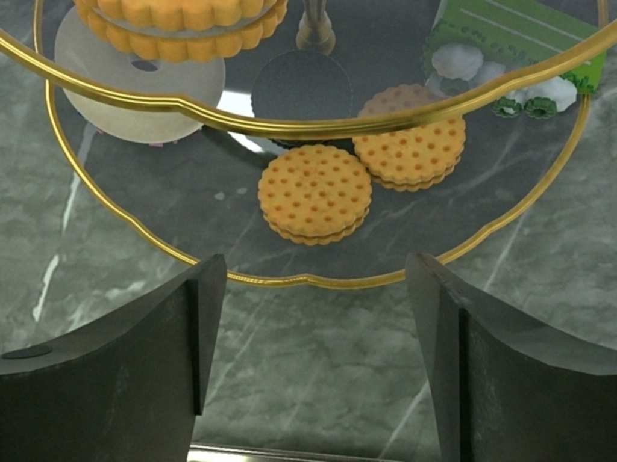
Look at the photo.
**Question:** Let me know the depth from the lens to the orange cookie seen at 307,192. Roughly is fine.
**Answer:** Approx. 20 cm

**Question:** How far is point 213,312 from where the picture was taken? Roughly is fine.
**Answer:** Approx. 14 cm

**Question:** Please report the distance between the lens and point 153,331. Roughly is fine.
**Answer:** Approx. 10 cm

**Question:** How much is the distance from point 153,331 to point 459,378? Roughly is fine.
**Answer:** Approx. 6 cm

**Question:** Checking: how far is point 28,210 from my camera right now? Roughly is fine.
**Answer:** Approx. 23 cm

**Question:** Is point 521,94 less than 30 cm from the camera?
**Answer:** Yes

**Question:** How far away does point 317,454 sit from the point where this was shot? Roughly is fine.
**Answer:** Approx. 20 cm

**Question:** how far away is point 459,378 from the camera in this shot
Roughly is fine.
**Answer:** Approx. 10 cm

